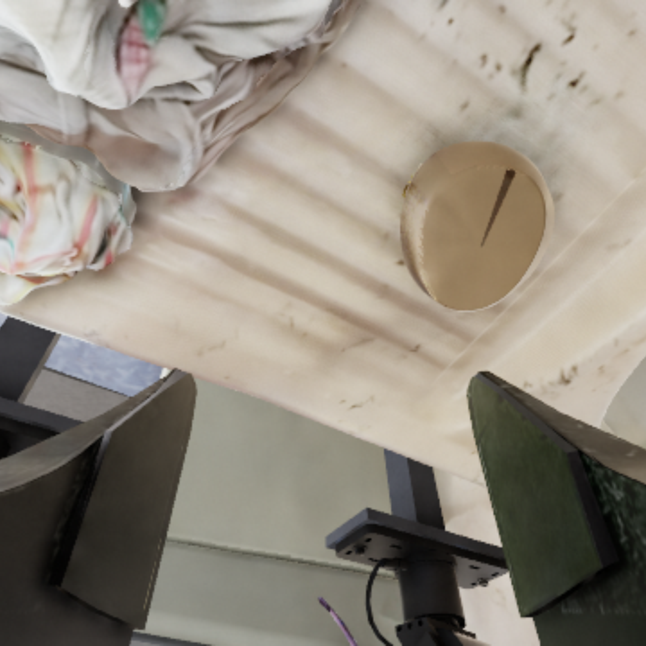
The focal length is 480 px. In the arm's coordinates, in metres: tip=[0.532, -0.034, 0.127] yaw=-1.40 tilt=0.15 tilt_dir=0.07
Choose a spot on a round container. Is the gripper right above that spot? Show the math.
Round container: at (462, 241)
Going straight down, the gripper lands at: (321, 144)
Error right in the image ≈ 0.074 m
Error up in the image ≈ -0.032 m
Image right, in the arm's axes = (cos(yaw), sin(yaw)) = (cos(-1.40), sin(-1.40)) = (0.170, -0.985)
Image up, in the arm's axes = (-sin(yaw), cos(yaw)) = (0.985, 0.170)
Move = error right × image right + error up × image up = 0.074 × (0.170, -0.985) + (-0.032) × (0.985, 0.170) = (-0.019, -0.078) m
Target = tip + move = (0.532, -0.034) + (-0.019, -0.078) = (0.513, -0.112) m
Length of the move = √((-0.019)² + (-0.078)²) = 0.080 m
Lined up (within 0.02 m)? 0.080 ≥ 0.02, so no
